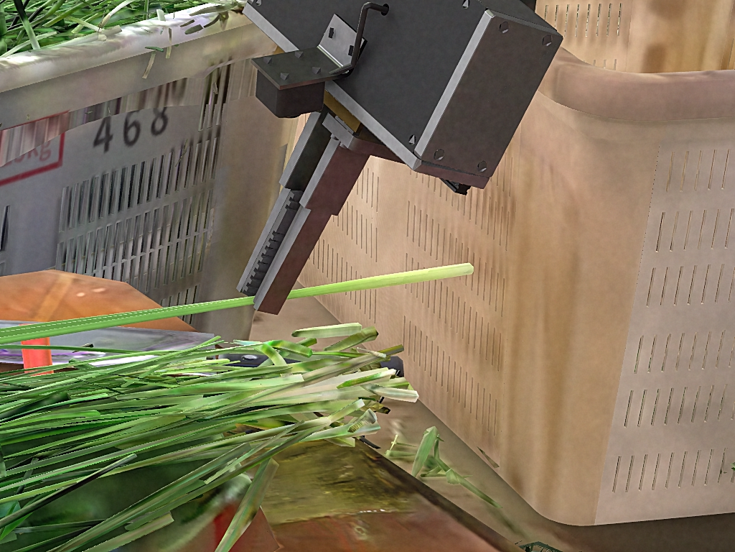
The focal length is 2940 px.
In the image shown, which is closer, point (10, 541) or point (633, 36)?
point (10, 541)

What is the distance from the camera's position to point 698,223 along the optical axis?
2.06 meters

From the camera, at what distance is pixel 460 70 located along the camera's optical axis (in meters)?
1.25

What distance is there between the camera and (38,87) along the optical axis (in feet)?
6.24

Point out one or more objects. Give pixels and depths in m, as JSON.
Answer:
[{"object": "long green leaf", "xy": [21, 334], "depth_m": 1.302}, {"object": "white plastic crate", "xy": [123, 136], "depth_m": 2.006}]

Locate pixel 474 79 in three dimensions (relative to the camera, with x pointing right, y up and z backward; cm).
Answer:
(4.5, 8.4, -125.4)

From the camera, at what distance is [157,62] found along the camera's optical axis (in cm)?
200.4

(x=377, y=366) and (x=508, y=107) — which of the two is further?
(x=377, y=366)

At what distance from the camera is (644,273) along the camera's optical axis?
6.752ft

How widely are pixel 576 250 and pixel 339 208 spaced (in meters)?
0.72

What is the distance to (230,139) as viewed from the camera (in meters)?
2.12

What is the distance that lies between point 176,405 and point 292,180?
12.8 centimetres

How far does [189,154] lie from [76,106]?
15.7 centimetres

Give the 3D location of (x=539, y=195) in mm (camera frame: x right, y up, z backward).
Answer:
(122, 57, -2086)

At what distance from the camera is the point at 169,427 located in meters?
1.38

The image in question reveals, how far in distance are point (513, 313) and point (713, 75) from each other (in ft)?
0.84

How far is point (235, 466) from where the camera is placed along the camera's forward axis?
4.624 feet

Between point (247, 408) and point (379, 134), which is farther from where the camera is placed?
point (247, 408)
